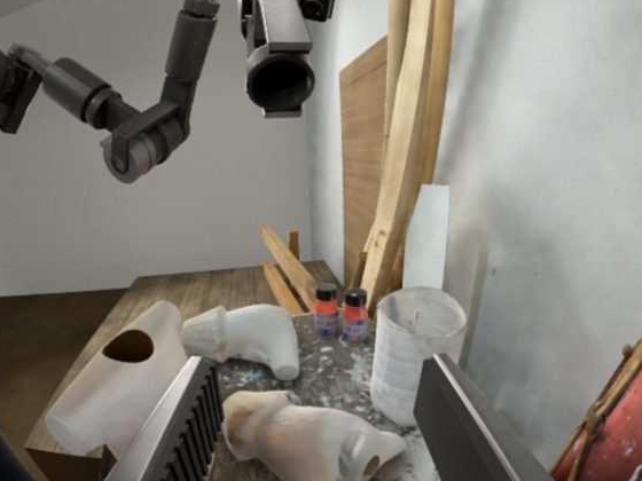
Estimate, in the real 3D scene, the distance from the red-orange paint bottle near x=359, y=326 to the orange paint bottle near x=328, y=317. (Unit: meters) I'd say 0.05 m.
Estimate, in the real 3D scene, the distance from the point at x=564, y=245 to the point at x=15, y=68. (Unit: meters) I'd say 1.05 m.
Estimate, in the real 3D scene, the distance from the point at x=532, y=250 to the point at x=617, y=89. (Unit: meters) I'd say 0.34 m.
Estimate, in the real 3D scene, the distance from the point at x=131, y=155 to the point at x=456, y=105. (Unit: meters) I'd say 0.68 m.
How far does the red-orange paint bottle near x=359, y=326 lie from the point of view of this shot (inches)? About 20 in.
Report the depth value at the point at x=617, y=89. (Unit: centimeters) Roughly 33 cm from the viewpoint.
